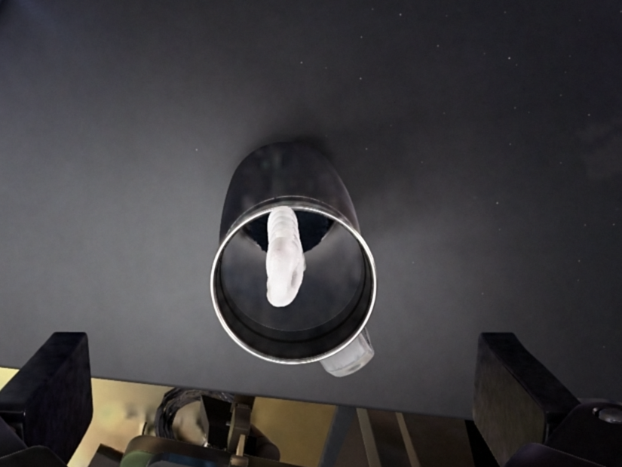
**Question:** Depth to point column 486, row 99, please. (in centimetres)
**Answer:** About 53.4 centimetres from the camera.

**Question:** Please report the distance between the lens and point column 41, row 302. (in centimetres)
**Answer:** Estimated at 55.5 centimetres.

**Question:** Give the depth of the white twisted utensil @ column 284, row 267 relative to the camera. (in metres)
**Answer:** Somewhere near 0.204 metres.

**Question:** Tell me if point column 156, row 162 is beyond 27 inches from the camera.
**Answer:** No

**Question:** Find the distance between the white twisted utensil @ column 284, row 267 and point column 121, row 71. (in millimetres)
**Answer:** Roughly 368 millimetres.

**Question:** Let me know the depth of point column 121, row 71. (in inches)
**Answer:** It's roughly 20.2 inches from the lens.

